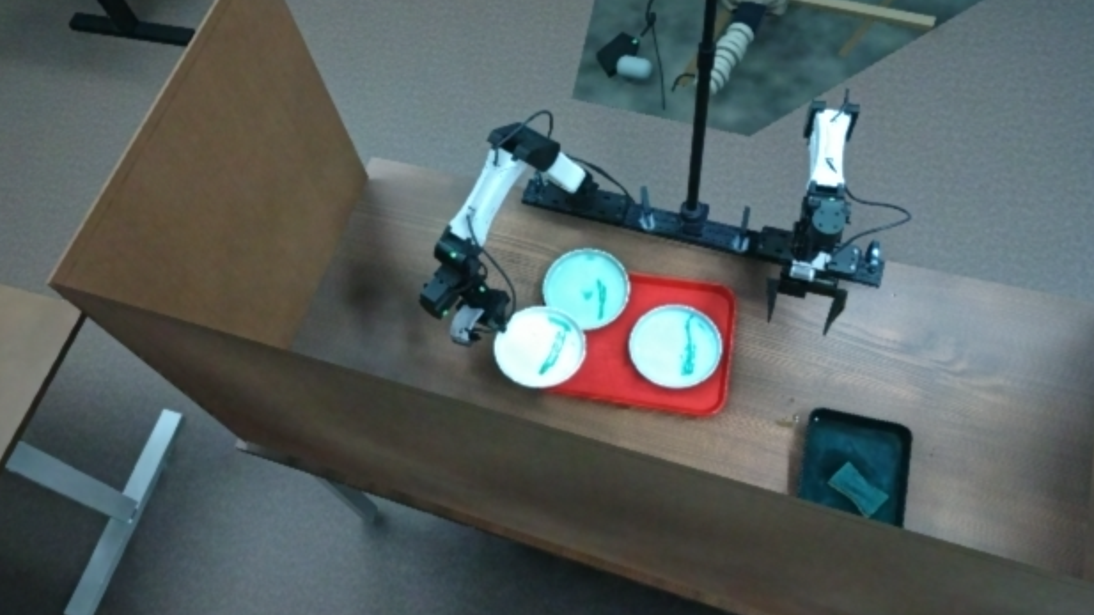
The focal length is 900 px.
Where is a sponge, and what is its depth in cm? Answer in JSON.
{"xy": [859, 490], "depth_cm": 167.1}
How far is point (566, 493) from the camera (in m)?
1.358
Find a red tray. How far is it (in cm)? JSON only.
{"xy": [598, 365], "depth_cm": 190.3}
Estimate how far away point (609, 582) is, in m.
2.407
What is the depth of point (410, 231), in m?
2.154
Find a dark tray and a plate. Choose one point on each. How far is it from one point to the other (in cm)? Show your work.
Dark tray: pixel (827, 442), depth ≈ 173.9 cm
Plate: pixel (690, 339), depth ≈ 188.8 cm
Gap across the image ≈ 29.5 cm
Depth gap = 188.8 − 173.9 = 14.9 cm
Total distance = √(gap across the image² + depth gap²) = √(29.5² + 14.9²) = 33.0 cm
